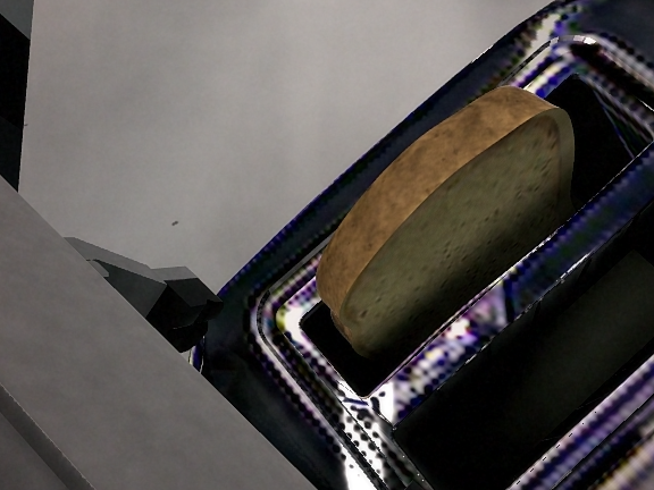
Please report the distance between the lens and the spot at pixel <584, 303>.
~30.8 centimeters
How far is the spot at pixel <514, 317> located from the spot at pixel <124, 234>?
~34.0 centimeters
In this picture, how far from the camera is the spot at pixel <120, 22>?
~54.9 centimeters
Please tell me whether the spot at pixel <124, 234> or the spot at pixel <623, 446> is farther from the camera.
the spot at pixel <124, 234>
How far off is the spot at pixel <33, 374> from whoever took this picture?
~9.6 centimeters
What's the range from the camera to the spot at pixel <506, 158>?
~21.0 centimeters
